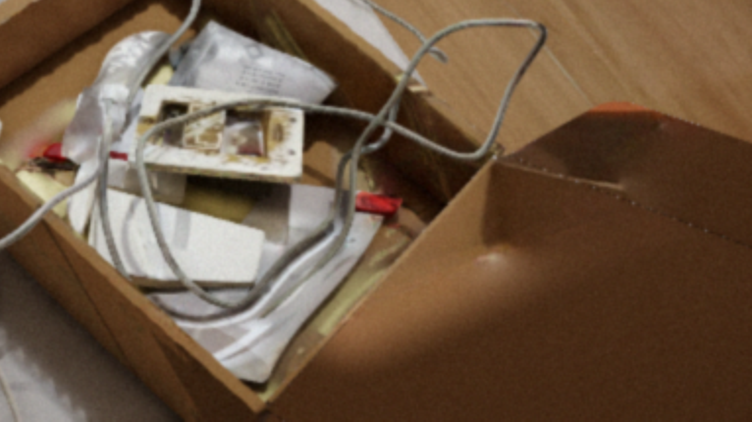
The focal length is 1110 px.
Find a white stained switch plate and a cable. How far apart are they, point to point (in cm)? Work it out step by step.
White stained switch plate: at (220, 152), depth ~ 66.3 cm
Cable: at (317, 267), depth ~ 64.8 cm
Difference in the image plane ~ 8.8 cm
Depth difference = 66.3 - 64.8 = 1.5 cm
Distance = sqrt(difference in the image plane**2 + depth difference**2) = sqrt(8.8**2 + 1.5**2) = 8.9 cm
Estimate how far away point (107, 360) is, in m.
0.601
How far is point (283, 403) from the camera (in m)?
0.529
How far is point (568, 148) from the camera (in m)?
0.641
